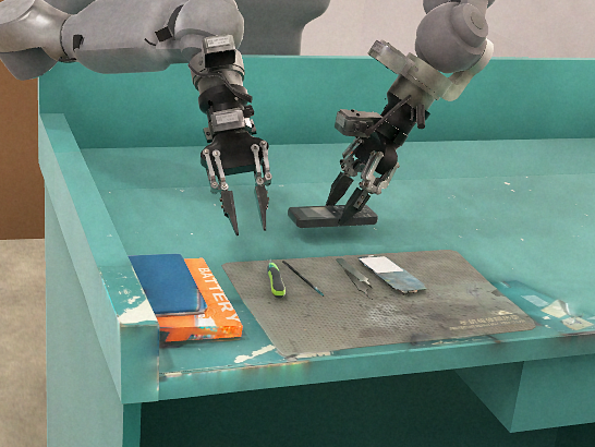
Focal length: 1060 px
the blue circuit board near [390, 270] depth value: 1.44 meters.
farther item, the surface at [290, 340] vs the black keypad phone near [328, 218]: The black keypad phone near [328, 218].
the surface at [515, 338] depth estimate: 1.31 meters.
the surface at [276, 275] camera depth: 1.38 meters.
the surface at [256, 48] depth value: 1.98 meters.
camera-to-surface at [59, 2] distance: 1.73 meters.
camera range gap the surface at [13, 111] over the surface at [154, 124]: 1.38 meters.
